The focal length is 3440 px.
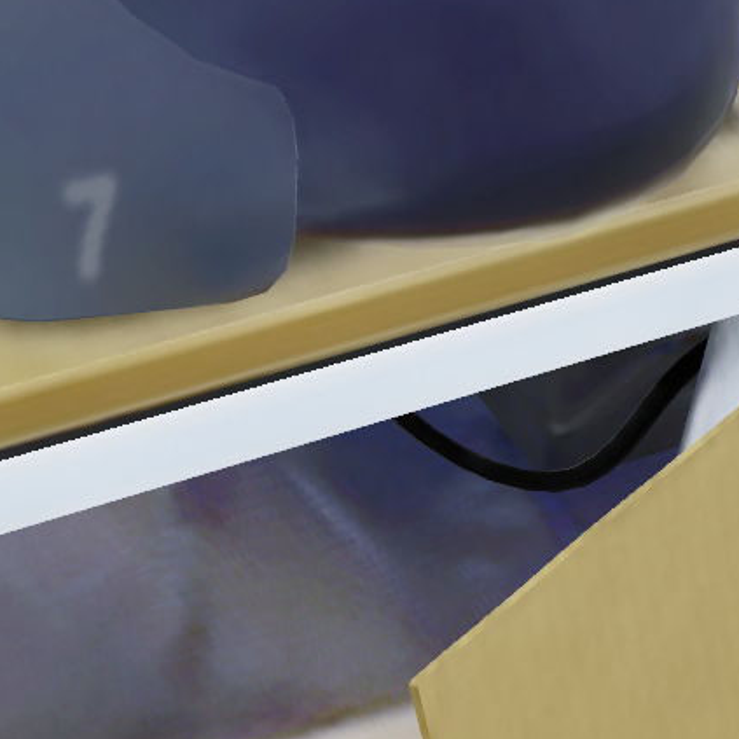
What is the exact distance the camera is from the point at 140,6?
2.637ft

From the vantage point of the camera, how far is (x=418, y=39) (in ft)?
2.61

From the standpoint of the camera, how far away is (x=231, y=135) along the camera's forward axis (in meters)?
0.81

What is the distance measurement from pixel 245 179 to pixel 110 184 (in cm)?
3.2

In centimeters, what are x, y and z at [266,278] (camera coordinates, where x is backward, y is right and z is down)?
(-81.2, -2.4, -2.1)

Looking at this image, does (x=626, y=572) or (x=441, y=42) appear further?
(x=626, y=572)

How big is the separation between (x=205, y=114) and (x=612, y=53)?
97 millimetres

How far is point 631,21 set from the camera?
0.81m

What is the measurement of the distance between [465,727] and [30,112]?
178 mm

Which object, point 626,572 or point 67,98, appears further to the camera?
point 626,572

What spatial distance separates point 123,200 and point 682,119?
144 millimetres

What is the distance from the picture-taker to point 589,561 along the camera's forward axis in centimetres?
84.2

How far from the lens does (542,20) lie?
0.80 m

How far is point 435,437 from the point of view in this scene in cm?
119.5

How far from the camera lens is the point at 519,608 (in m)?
0.82

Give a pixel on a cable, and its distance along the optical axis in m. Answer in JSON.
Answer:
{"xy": [603, 460], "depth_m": 1.213}

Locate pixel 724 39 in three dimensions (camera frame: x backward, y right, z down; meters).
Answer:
(-0.848, 0.087, -0.081)
